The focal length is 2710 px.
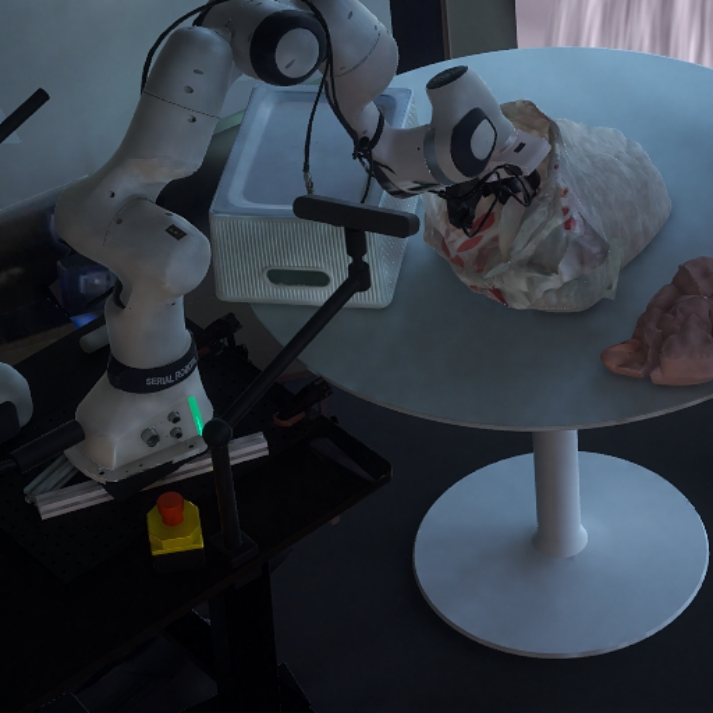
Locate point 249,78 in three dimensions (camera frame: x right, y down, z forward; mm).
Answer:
(-215, -560, 5466)

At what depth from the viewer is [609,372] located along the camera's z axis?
4030 millimetres

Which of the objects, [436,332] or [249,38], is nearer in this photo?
[249,38]

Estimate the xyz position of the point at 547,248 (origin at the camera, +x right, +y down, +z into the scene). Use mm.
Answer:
(285, -161, 4035)

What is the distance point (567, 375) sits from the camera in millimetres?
4033

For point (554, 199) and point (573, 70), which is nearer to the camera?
point (554, 199)

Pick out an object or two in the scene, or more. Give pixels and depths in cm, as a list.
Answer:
- stop button (167, 532): 374.5 cm
- off-white rounded bar (93, 344): 415.0 cm

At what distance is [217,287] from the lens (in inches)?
166.40

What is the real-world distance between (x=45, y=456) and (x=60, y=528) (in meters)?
0.108

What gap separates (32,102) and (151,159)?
16.68 inches

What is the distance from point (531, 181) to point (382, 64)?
1.273 ft

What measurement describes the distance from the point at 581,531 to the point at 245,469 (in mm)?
1018

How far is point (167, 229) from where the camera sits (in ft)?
12.016

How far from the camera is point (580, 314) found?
13.586ft

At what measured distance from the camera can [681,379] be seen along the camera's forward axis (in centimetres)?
397.8

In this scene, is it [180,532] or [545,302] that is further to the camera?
[545,302]

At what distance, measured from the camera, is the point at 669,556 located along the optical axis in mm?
4750

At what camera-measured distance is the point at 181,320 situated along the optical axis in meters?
3.818
